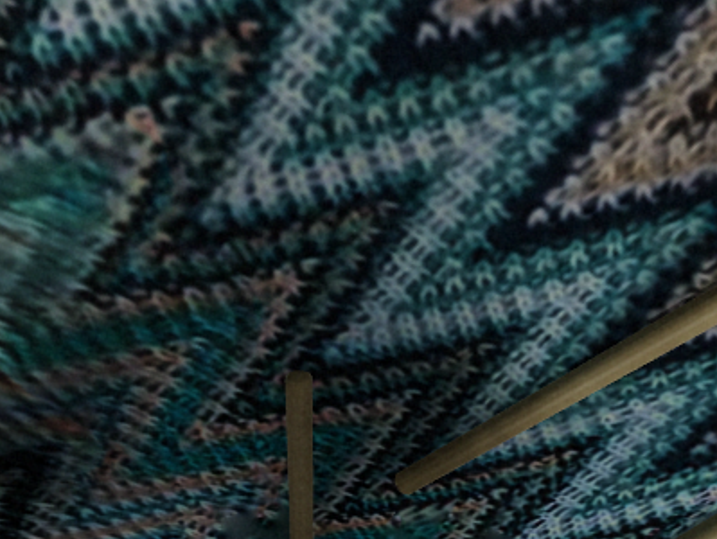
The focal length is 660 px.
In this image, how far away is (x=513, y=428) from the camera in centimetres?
15.7

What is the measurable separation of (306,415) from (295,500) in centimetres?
2.9

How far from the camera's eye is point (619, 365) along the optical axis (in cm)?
15.0

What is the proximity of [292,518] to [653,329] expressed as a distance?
0.097 meters

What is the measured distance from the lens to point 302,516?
0.549 ft

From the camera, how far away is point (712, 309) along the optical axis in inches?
5.68

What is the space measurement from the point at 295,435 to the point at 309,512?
0.028 m

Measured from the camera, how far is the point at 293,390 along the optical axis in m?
0.146

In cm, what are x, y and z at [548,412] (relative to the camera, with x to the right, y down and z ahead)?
(4.3, 3.3, 15.5)

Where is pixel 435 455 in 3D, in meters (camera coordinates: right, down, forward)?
(0.019, 0.046, 0.164)

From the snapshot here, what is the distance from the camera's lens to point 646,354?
14.8 centimetres

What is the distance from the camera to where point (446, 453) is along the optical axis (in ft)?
0.532

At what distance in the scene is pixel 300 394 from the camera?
0.482ft

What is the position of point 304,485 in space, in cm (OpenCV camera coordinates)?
(-1.3, 5.4, 16.2)

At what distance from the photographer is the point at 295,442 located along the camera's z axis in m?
0.154

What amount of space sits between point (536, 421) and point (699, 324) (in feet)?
0.130
